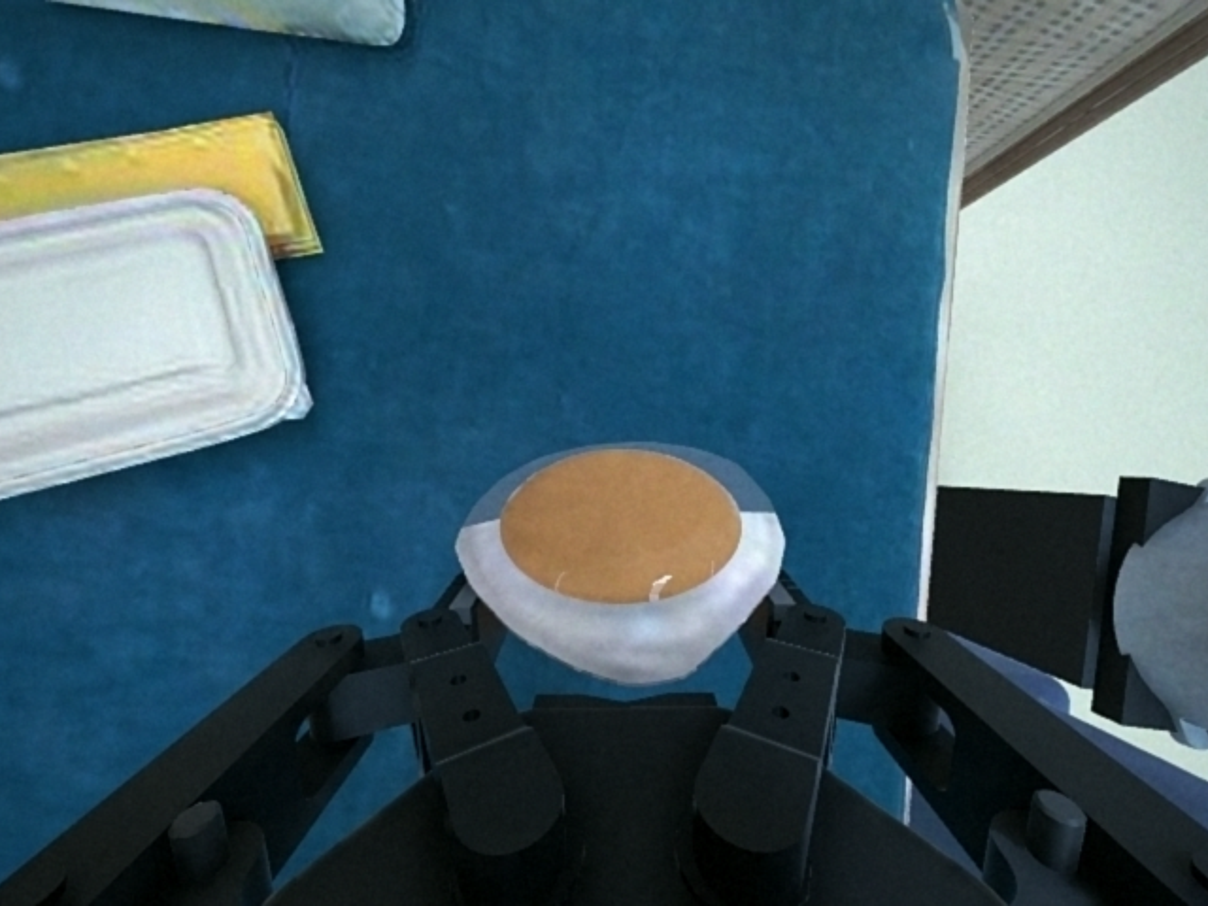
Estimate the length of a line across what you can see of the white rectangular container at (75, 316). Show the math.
Actual span ≈ 12.8 cm
Edge pixels: (53, 211), (108, 471)
Span in the image = √((108 − 53)² + (471 − 211)²) = 266 px
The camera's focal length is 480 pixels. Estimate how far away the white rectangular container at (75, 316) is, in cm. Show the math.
Depth = focal length × actual span ÷ span in the image = 480 × 12.8 ÷ 266 = 23.1 cm
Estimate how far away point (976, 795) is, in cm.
7.5
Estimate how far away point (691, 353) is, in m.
0.305
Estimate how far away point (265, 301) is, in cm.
24.3
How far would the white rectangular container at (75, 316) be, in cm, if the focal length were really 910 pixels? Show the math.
Depth = focal length × actual span ÷ span in the image = 910 × 12.8 ÷ 266 = 43.8 cm
